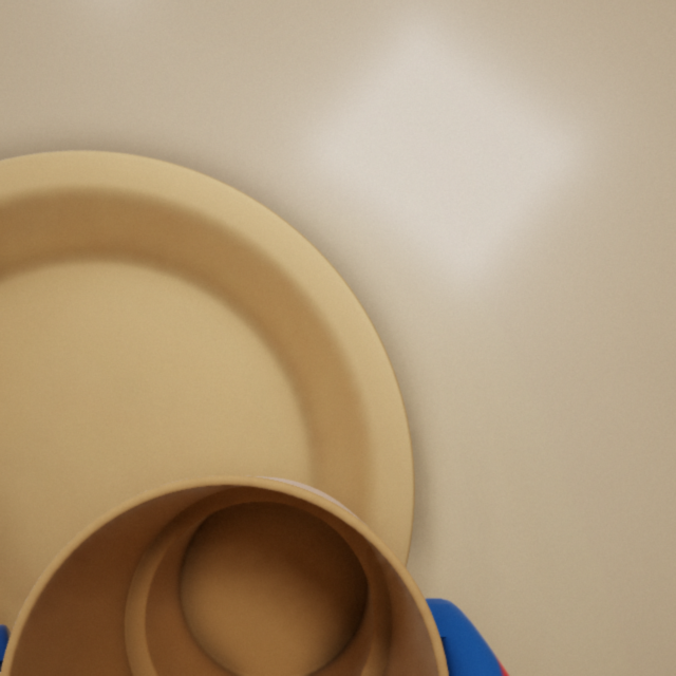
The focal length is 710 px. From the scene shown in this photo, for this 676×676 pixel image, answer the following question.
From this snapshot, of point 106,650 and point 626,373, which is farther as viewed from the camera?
point 626,373

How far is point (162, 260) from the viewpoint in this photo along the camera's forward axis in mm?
187

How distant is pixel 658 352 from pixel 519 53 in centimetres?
9.1

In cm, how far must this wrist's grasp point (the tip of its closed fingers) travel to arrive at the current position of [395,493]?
6.4

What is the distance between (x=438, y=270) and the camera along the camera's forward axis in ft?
0.631

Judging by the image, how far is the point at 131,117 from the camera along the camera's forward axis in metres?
0.195

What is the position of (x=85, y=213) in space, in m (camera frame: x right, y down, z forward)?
(-0.064, -0.032, 0.180)

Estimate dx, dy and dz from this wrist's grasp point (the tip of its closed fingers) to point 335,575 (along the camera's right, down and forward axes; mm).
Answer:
(1, 10, 41)

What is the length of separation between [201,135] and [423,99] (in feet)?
0.203

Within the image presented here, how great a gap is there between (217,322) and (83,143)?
2.47 inches

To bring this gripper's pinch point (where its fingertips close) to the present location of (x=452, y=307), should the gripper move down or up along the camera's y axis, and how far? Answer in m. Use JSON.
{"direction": "up", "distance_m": 0.048}

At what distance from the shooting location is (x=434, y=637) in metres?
0.085

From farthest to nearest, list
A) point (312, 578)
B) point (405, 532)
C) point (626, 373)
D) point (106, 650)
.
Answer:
1. point (626, 373)
2. point (405, 532)
3. point (312, 578)
4. point (106, 650)

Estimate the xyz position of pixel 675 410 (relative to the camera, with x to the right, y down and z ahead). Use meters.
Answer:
(0.090, 0.019, 0.189)

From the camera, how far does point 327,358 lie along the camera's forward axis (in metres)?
0.176

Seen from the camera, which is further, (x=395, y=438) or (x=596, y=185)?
(x=596, y=185)

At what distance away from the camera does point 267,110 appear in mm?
196

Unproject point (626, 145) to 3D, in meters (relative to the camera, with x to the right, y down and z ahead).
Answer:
(0.079, -0.053, 0.195)

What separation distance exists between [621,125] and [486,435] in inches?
3.68

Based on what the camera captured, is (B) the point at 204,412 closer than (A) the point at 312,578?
No

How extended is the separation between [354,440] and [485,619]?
60mm

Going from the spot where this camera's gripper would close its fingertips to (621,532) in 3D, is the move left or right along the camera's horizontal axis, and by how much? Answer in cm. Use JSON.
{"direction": "right", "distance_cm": 7.6}

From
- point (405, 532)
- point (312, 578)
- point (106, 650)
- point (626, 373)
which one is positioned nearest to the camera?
point (106, 650)

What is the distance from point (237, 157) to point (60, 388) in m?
0.077

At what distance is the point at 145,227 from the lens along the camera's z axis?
0.595ft

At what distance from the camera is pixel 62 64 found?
196mm

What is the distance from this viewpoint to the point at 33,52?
19.7cm
